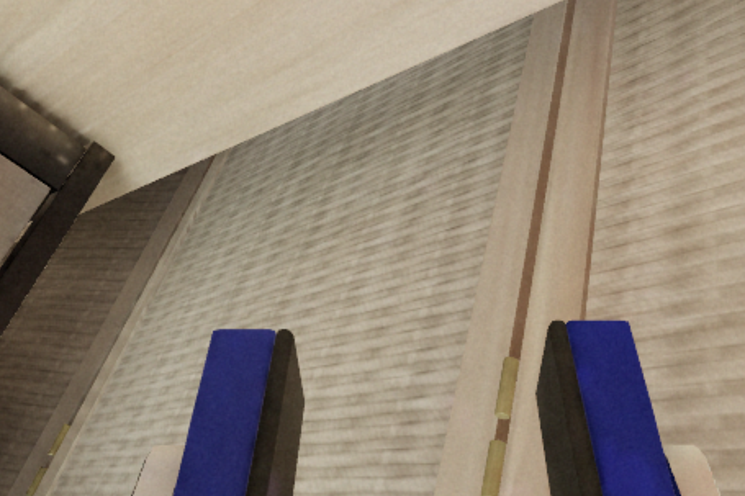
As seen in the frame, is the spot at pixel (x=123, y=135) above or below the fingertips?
Above
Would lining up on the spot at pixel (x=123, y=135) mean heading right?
Nope
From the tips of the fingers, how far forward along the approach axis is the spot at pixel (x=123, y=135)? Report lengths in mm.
Around 303 mm
